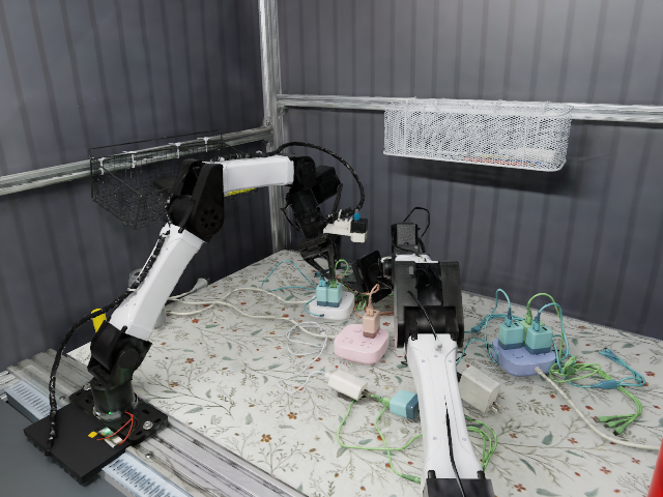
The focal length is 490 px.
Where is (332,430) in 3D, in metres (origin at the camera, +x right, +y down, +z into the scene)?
(0.001, 0.295, 0.803)

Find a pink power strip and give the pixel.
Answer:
(374,349)

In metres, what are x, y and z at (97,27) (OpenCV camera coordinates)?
(-0.476, -0.450, 1.006)

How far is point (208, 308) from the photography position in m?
1.196

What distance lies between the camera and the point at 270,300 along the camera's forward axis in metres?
1.239

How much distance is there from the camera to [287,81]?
1.411m

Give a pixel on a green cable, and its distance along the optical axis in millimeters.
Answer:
(415,479), 695 millimeters

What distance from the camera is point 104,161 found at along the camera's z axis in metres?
1.050

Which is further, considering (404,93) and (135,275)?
(404,93)

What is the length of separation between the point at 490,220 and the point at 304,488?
769mm

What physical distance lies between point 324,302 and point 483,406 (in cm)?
43.1

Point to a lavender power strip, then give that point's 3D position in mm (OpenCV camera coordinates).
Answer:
[521,359], at (352, 206, 916)

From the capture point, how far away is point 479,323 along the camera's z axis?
1100 millimetres

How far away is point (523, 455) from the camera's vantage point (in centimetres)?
74.0

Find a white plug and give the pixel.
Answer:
(351, 387)

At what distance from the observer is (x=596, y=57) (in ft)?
3.143

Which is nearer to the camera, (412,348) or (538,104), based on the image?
(412,348)

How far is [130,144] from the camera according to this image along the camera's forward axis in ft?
3.677

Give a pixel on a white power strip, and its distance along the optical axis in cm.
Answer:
(349, 296), 117.8 cm

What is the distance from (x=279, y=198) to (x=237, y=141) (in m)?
0.244

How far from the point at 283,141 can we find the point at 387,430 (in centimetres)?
95.2
